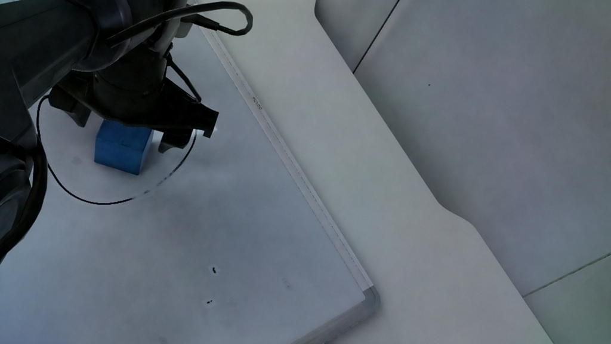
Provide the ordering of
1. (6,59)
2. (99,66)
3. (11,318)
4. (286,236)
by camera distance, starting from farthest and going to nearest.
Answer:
(286,236) → (11,318) → (99,66) → (6,59)

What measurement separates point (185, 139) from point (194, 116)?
0.97 inches

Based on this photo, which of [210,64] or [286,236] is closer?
[286,236]

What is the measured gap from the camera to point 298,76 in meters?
0.824

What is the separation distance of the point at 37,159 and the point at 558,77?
0.567 meters

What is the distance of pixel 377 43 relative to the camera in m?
0.849

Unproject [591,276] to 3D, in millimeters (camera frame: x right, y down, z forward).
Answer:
(328, 120, 677)

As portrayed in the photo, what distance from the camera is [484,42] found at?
69.7 centimetres

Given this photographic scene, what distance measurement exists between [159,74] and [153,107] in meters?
0.059

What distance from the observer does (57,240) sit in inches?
23.09

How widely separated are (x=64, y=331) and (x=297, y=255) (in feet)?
0.828

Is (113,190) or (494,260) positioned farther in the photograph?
(494,260)

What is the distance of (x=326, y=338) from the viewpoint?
633 mm

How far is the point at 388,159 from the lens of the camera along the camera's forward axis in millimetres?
804

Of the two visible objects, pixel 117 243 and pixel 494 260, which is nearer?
pixel 117 243

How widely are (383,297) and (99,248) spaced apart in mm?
326

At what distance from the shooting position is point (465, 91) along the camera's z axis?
74.5 centimetres

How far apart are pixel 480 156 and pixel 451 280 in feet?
0.533

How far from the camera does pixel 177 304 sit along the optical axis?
1.955 feet

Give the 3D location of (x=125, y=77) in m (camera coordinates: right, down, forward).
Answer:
(-0.139, -0.073, 0.454)

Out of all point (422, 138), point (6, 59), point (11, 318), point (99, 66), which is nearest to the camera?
point (6, 59)

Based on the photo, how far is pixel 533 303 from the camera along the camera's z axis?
76.2 centimetres

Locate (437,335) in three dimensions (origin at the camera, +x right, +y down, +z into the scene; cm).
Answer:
(15.6, 19.3, 69.8)
